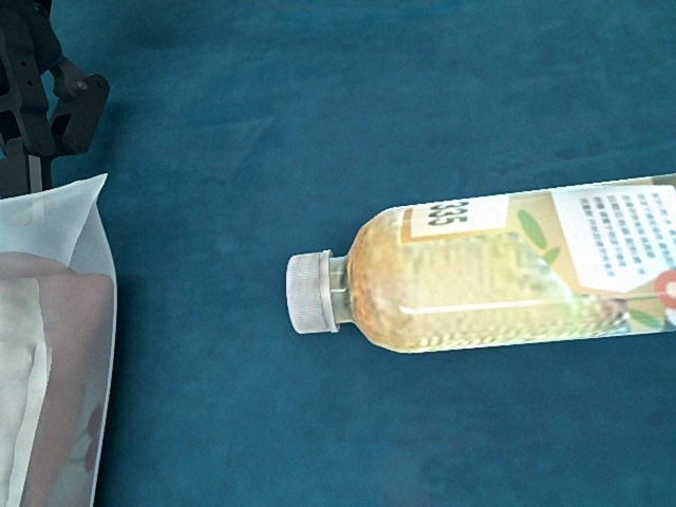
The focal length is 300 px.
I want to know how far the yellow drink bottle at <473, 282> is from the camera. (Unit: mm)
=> 101 mm
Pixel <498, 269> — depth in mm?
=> 101 mm
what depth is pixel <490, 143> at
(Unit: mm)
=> 184 mm
